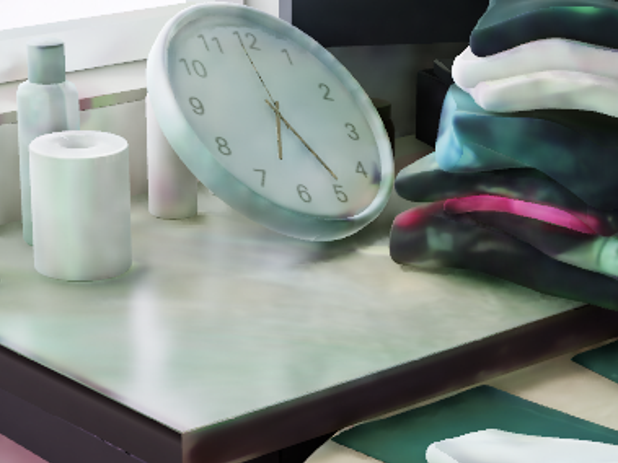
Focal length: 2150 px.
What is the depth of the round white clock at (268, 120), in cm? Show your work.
Actual size ≈ 30.6 cm
Edges: (169, 21), (369, 221)
Size in pixels = √((369 - 169)² + (221 - 21)²) = 283 px
Depth = focal length × actual size / size in pixels = 2150 × 30.6 / 283 = 232.5 cm
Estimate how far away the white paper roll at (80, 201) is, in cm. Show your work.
Actual size ≈ 16.1 cm
Edges: (77, 130), (84, 281)
Size in pixels = √((84 - 77)² + (281 - 130)²) = 151 px
Depth = focal length × actual size / size in pixels = 2150 × 16.1 / 151 = 229.2 cm
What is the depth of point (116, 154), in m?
2.170
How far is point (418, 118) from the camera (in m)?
2.731
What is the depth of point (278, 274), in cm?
223.9
